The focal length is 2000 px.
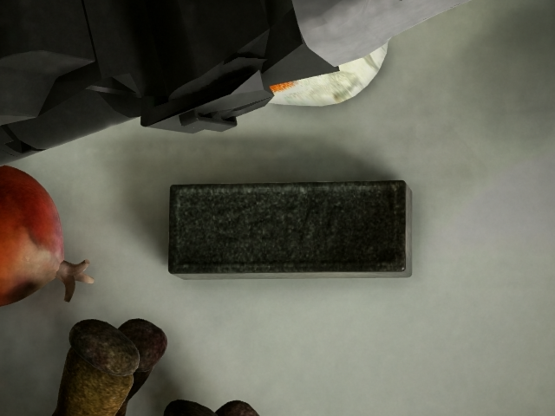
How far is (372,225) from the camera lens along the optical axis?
1029 millimetres

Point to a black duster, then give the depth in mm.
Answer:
(310,240), 1033 mm

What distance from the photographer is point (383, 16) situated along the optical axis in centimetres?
76.7

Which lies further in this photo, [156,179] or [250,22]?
[156,179]

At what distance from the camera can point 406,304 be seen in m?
1.05

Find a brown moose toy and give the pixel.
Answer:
(131, 347)

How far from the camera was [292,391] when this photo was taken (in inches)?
41.57

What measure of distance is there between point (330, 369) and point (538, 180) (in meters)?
0.15

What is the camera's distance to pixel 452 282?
1049 millimetres

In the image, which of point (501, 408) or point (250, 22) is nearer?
point (250, 22)

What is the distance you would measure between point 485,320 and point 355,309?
0.226 feet

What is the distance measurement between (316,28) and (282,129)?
32.1 centimetres

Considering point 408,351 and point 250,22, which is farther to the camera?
point 408,351

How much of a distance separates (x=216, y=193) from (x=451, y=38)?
0.498ft

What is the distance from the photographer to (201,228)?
1.04 m

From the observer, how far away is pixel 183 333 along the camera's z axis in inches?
42.17

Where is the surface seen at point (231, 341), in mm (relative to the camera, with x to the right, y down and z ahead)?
(-24, 71, 1066)

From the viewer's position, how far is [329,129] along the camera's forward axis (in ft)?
3.52

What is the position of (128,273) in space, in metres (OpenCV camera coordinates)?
(-0.080, 0.035, 1.081)
